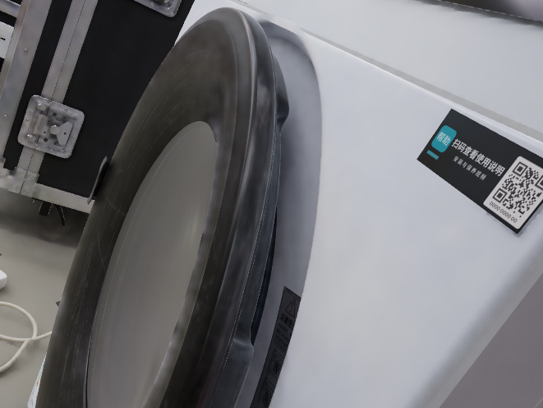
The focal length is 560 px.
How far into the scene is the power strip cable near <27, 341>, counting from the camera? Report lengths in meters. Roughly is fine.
1.00 m
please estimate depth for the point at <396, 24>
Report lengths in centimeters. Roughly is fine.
31 cm
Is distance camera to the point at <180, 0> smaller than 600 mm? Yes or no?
no
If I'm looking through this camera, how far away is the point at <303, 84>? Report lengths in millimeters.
404 mm
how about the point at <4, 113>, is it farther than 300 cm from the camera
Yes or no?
no
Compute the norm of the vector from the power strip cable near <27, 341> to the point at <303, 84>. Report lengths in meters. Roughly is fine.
0.84 m
